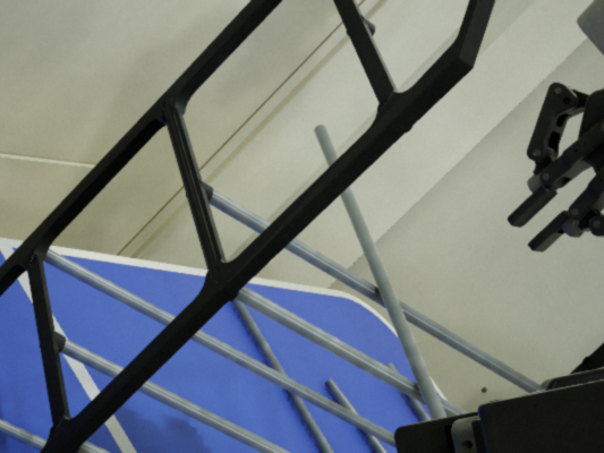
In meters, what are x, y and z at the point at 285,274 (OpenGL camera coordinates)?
(-0.020, -0.058, -2.174)

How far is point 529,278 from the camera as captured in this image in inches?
79.58

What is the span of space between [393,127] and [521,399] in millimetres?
290

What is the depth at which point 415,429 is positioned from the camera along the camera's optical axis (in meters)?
0.676

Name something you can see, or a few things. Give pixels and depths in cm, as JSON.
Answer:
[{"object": "grey rod", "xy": [252, 326], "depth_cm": 163.4}, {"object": "black rack", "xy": [229, 288], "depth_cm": 93.9}]

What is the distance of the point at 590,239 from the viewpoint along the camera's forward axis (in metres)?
1.988

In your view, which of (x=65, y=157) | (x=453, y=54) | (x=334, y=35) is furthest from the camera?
(x=334, y=35)

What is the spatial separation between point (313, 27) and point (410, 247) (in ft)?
1.361

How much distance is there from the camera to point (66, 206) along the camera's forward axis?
1104 millimetres

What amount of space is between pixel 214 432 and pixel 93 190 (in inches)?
16.03

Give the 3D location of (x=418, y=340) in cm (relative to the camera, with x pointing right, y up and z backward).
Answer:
(13.5, -13.2, -208.6)

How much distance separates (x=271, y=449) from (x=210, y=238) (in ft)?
0.747

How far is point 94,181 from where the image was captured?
3.585 ft

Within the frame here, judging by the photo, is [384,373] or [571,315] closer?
[384,373]

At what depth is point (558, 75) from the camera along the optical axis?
2016 millimetres

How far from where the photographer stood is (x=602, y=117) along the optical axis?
4.265ft

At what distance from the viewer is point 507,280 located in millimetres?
2035

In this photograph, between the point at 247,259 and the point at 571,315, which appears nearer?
the point at 247,259
